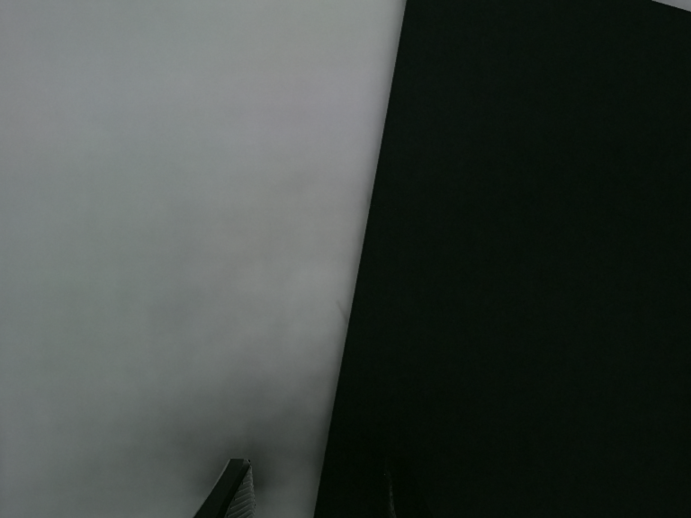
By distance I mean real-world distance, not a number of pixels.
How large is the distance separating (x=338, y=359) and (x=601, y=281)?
0.306ft

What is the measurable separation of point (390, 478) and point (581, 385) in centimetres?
7.7

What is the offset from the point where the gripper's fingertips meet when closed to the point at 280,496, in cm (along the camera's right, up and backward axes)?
(-1.3, -1.1, -0.9)

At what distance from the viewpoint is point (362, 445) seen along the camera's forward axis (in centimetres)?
12.8

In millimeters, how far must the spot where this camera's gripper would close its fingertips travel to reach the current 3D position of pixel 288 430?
17

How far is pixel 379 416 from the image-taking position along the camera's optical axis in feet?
0.419

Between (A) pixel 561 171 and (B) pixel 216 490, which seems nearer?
(B) pixel 216 490

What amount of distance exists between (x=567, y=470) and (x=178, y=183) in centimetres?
16.3

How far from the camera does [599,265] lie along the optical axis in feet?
0.436

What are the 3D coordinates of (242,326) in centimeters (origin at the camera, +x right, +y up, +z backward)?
(-3.3, -2.1, -12.3)

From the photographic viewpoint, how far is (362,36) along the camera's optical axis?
120 millimetres

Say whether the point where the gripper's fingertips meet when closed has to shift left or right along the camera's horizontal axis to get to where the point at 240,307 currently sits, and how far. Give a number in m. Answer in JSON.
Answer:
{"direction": "left", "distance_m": 0.025}

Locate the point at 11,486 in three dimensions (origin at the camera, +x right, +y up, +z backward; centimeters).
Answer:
(-10.2, -6.9, -11.9)

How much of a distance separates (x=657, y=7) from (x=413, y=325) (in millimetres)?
131

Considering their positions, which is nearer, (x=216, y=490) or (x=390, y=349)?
(x=216, y=490)

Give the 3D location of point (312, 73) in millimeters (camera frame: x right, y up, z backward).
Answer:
(-10, 57, -120)

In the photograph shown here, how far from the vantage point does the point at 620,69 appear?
0.128m

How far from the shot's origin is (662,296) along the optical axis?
0.449 feet

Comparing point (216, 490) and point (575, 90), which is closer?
point (216, 490)

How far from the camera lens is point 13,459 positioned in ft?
0.388

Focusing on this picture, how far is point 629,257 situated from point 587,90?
58 millimetres

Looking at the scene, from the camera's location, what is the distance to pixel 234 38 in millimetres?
116

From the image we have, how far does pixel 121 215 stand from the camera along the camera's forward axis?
0.382 ft

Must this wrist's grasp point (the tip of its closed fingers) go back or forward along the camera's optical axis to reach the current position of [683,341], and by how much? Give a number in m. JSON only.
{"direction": "forward", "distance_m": 0.019}

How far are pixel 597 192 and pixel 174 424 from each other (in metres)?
0.157
